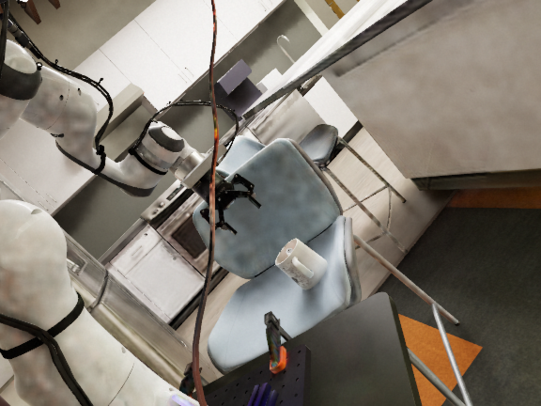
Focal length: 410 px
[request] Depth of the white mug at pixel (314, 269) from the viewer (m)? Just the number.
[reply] 1.04
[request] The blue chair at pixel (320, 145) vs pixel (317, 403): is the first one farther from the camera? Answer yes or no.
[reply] Yes.
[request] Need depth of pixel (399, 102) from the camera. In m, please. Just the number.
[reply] 1.88
